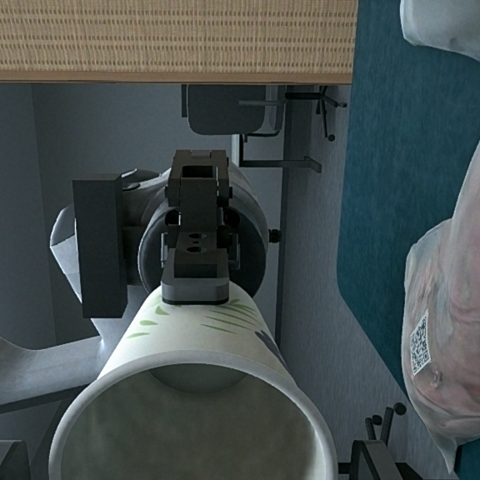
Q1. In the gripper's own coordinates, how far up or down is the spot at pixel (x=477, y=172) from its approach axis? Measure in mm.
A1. up by 38 mm

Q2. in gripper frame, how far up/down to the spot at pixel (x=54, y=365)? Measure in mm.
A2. down by 140 mm

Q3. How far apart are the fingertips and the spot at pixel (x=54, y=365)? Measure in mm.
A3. 341 mm

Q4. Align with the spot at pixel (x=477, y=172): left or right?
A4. right

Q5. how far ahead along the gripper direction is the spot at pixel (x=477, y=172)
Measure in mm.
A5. 260 mm

